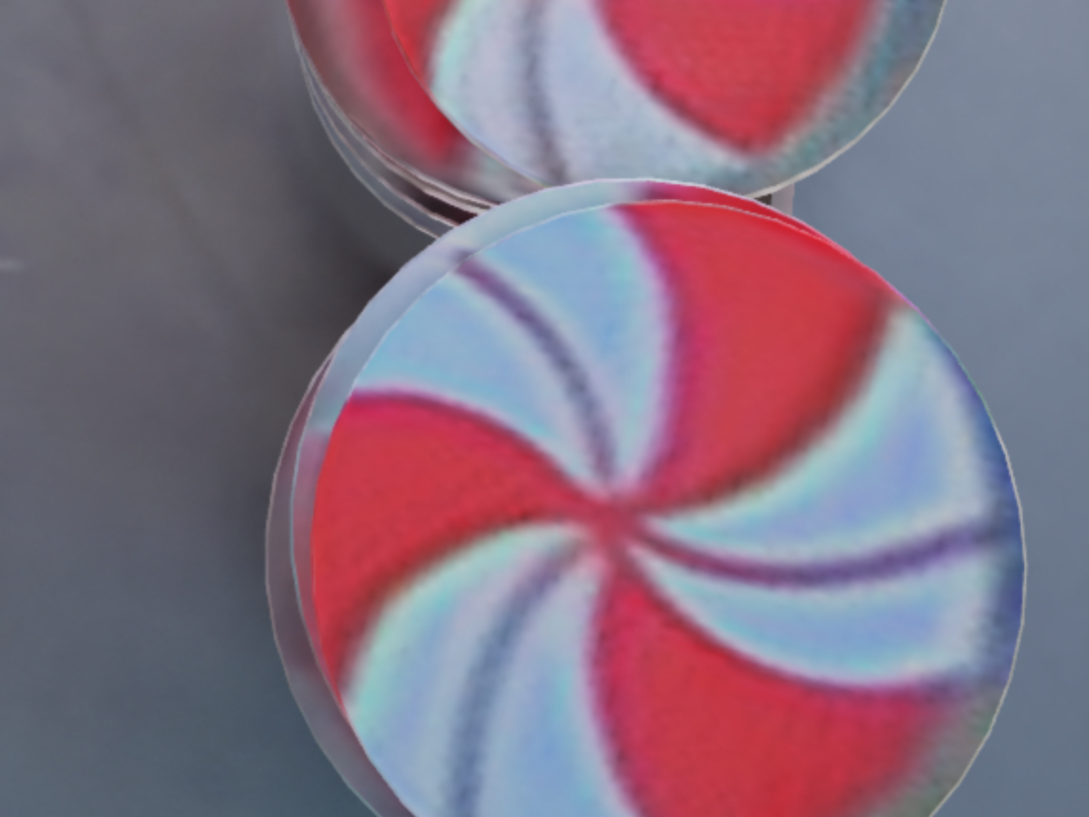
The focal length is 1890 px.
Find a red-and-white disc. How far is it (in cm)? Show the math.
Pixel: (650, 660)
Edge pixels: (309, 543), (1023, 543)
Size in pixels = 1023 - 309 = 714 px
Physical size: about 9.8 cm
Distance from the camera = focal length * physical size / size in pixels = 1890 * 9.8 / 714 = 25.9 cm
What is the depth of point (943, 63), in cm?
39.8
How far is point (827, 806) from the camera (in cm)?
25.5
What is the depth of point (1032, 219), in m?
0.391
